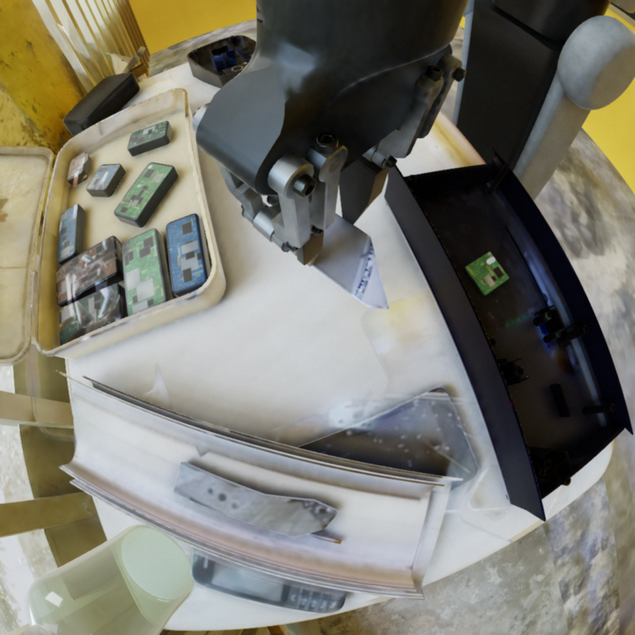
| depth of the black rounded box seen at column 122, row 92 | 338 millimeters. |
| depth of pixel column 60, row 219 | 281 millimeters. |
| depth of pixel column 376, row 107 | 79 millimeters. |
| depth of pixel column 420, row 40 | 45 millimeters. |
| depth of pixel column 457, row 462 | 206 millimeters. |
| depth of pixel column 84, row 295 | 249 millimeters. |
| lens-to-pixel column 539, row 74 distance | 256 millimeters. |
| viewer distance to pixel column 170, row 139 | 317 millimeters. |
